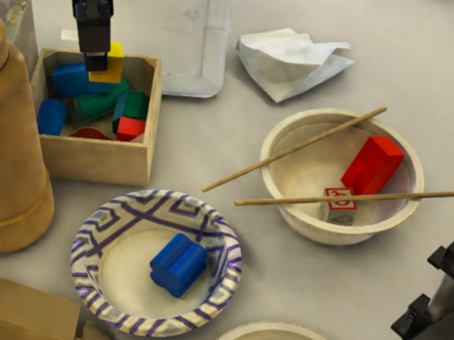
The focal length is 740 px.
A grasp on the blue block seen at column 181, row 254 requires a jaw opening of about 0.053 m.
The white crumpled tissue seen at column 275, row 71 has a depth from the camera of 0.835 m.
